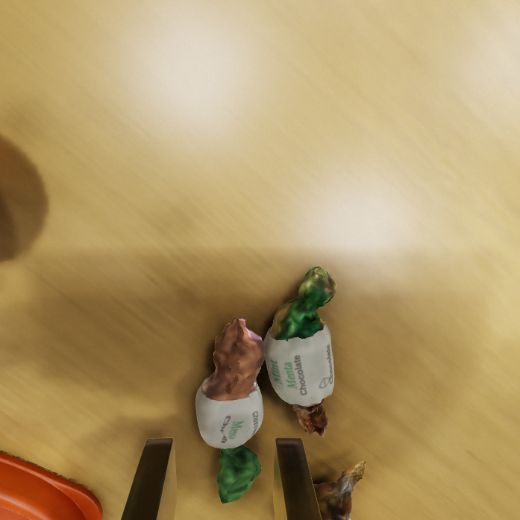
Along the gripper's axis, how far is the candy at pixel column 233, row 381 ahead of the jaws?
1.5 centimetres
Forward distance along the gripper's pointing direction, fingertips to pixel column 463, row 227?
3.1 centimetres
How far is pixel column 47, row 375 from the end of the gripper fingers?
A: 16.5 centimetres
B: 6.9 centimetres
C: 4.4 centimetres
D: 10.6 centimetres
B
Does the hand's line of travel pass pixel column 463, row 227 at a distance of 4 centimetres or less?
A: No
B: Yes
A
